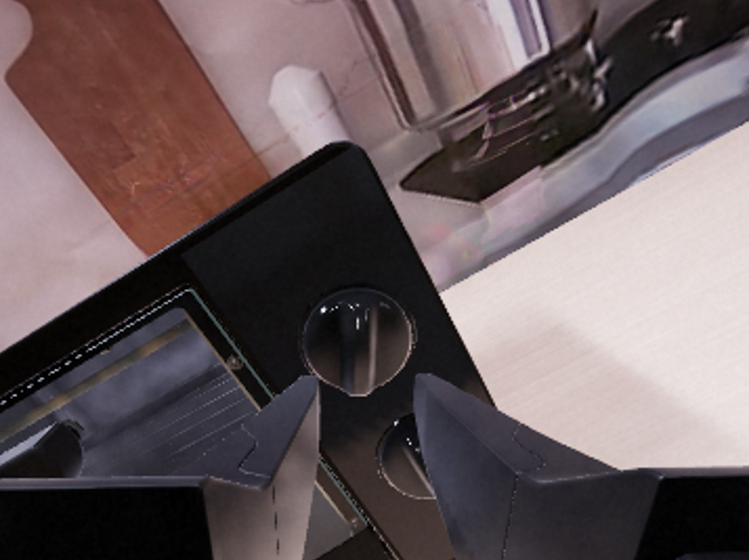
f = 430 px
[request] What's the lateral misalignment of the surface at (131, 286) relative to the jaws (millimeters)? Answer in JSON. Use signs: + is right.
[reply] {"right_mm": -72}
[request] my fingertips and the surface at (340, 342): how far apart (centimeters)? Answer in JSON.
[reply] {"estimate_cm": 2.9}
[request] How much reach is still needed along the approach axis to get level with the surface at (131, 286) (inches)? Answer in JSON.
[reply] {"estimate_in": 1.3}
